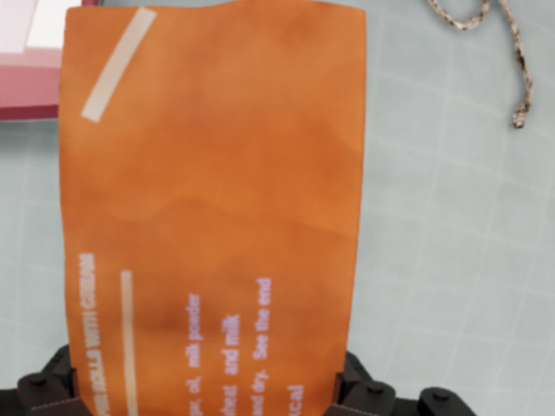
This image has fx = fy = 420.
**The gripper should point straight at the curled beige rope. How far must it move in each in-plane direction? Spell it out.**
one hundred ninety-one millimetres to the right / one hundred seven millimetres up

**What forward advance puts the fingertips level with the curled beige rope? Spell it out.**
seventy-two millimetres

